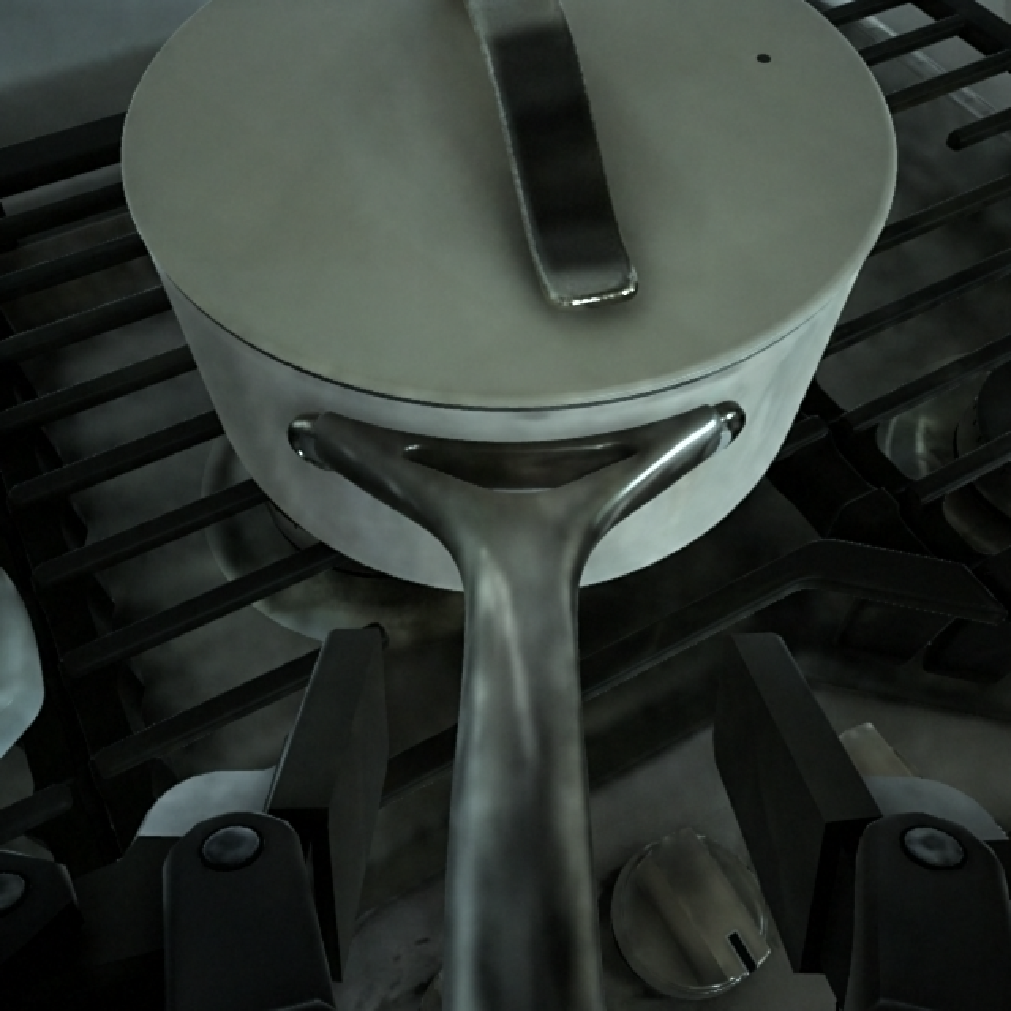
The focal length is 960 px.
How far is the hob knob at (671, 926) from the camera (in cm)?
27.3
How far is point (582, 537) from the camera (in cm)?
19.9
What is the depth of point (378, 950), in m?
0.285
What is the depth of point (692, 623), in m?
0.296
